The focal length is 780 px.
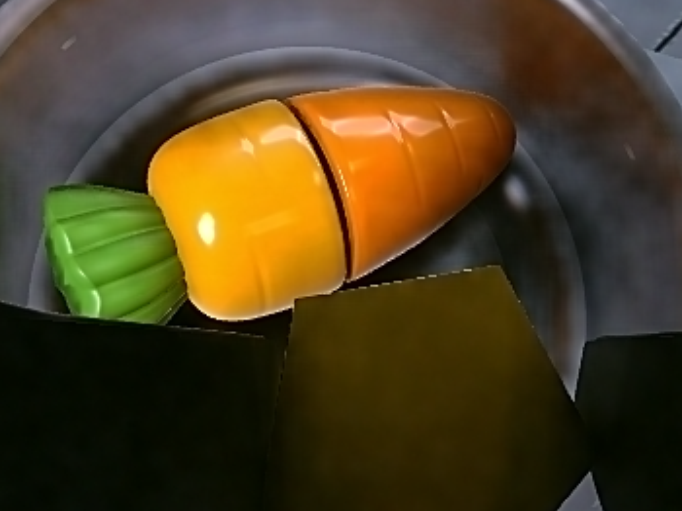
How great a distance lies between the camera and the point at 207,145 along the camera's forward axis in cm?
13.1

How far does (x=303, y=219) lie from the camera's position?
12.9 cm

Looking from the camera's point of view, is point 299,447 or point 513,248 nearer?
point 299,447

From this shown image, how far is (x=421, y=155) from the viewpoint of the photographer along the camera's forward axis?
0.138 metres

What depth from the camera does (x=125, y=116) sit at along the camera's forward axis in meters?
0.162

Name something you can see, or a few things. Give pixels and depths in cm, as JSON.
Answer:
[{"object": "toy carrot", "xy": [443, 149], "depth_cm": 14.0}, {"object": "yellow block", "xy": [468, 437], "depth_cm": 9.1}]

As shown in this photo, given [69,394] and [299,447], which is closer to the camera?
[69,394]

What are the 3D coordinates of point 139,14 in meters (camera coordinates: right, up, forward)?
(-0.036, 0.043, 0.140)

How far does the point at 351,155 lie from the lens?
0.132 meters

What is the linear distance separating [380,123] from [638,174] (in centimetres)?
4.6

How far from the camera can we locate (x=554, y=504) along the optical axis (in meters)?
0.090

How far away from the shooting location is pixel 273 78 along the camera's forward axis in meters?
0.173

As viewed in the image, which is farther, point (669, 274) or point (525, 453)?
point (669, 274)

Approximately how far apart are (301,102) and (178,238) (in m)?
0.033

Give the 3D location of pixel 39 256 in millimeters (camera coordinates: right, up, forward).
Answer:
(-58, 0, 154)

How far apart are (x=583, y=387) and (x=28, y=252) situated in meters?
0.104

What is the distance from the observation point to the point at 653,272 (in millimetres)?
133

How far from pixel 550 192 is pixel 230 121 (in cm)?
7.2
